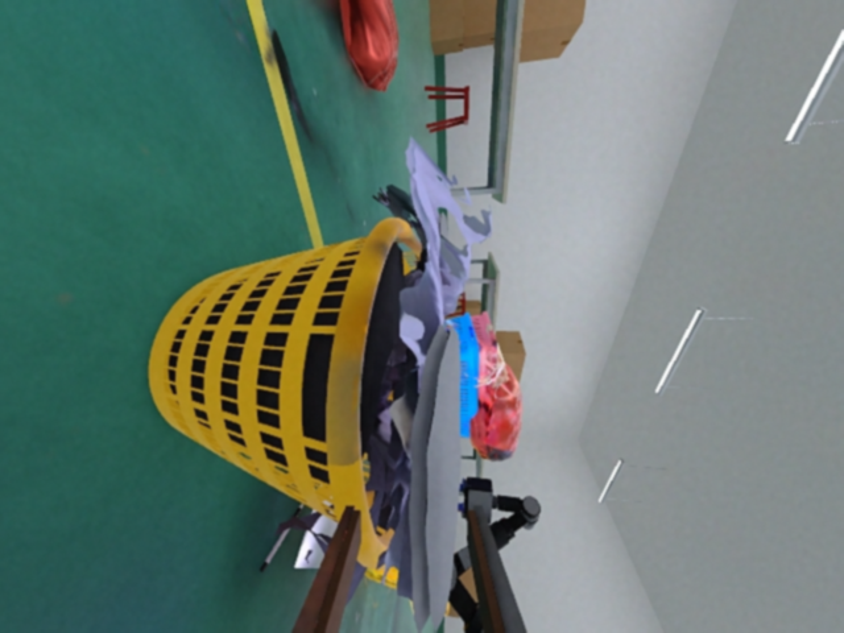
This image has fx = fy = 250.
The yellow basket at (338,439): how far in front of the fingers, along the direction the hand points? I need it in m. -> 0.068 m forward.
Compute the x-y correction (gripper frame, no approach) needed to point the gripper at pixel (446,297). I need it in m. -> 0.039 m right and 0.101 m up, roughly.
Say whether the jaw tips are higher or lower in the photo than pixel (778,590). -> In the photo, the jaw tips appear higher than pixel (778,590).
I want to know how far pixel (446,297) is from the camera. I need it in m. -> The camera is 0.360 m from pixel (446,297).
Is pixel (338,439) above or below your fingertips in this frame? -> Pixel (338,439) appears above the fingertips in the frame.
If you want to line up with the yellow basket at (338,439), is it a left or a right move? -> Left.
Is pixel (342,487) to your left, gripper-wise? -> yes
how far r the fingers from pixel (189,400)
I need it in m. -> 0.291 m.
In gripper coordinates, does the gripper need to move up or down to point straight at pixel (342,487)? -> You'd move down.
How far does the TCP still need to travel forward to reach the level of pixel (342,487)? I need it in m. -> Around 0.069 m to go.
